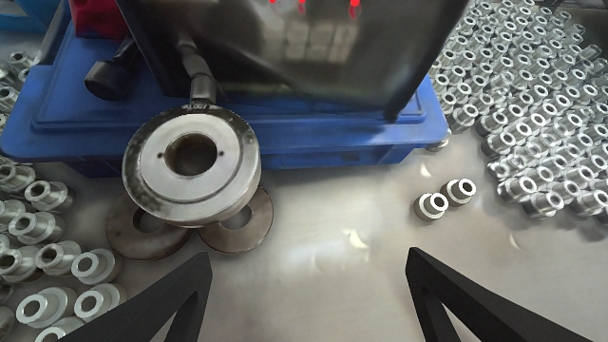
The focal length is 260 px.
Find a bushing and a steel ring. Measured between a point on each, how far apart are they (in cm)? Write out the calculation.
Bushing: pixel (502, 165), depth ≈ 30.2 cm
Steel ring: pixel (190, 159), depth ≈ 18.5 cm
Offset in the image plane ≈ 31.4 cm
Depth offset = 30.2 - 18.5 = 11.7 cm
Distance = sqrt(offset in the image plane^2 + depth offset^2) = sqrt(31.4^2 + 11.7^2) = 33.5 cm
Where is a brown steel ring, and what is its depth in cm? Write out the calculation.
Position in the image: (160, 243)
Opposite edges: (108, 214), (175, 251)
Span in the image = sqrt((175 - 108)^2 + (251 - 214)^2) = 77 px
Physical span ≈ 7.1 cm
Distance from the camera = focal length * physical span / span in the image = 260 * 7.1 / 77 = 24.0 cm
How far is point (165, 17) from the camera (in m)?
0.16
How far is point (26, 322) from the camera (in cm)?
18.8
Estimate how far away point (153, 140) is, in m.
0.17
